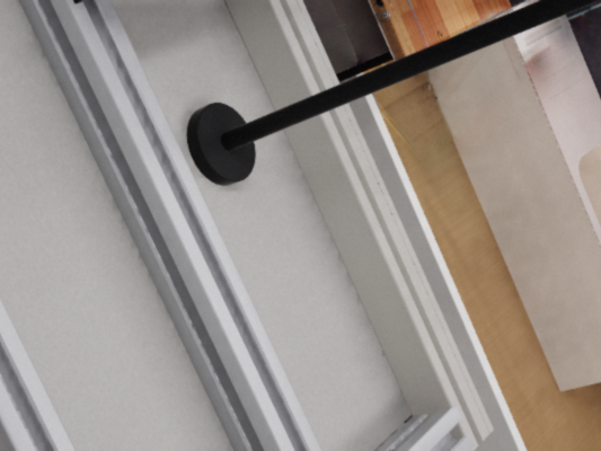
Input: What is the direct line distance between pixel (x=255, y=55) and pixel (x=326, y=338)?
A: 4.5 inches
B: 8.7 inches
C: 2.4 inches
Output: B
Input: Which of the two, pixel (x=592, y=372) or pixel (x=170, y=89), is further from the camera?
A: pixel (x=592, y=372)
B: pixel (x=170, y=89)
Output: A
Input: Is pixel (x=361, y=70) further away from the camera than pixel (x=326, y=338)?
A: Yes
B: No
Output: A
